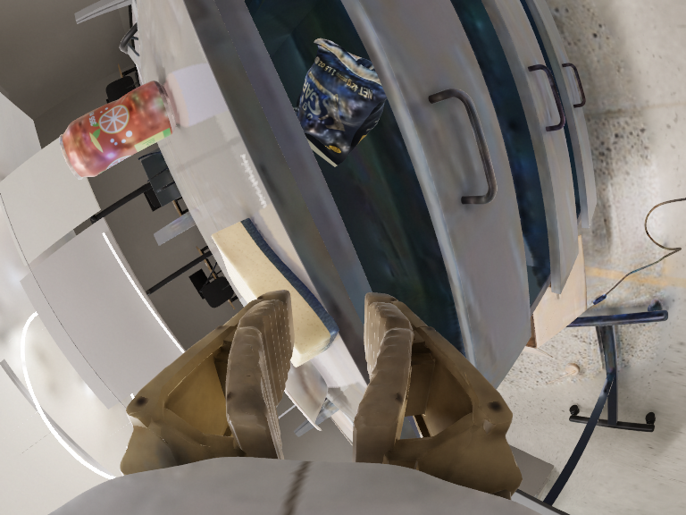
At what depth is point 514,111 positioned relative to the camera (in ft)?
1.363

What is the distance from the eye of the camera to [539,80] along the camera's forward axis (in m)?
0.316

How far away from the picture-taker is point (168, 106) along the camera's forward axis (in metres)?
0.231

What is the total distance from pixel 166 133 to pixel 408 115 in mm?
236

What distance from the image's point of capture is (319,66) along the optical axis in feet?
0.957

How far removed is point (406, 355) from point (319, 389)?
0.289 m

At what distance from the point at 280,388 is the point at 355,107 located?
0.281 metres

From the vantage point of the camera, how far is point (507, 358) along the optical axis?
0.335 m

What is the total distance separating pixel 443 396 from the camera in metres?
0.076

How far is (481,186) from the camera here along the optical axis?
0.253 m

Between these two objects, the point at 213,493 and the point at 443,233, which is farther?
the point at 443,233

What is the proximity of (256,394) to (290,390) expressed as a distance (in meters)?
0.272

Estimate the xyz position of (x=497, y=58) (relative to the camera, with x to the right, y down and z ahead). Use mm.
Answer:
(260, -335, 379)

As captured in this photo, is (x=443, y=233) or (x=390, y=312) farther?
(x=443, y=233)

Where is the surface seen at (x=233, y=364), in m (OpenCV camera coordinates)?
(-0.026, 0.025, 0.064)

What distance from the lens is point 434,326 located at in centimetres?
41.5

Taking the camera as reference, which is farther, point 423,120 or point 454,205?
point 454,205
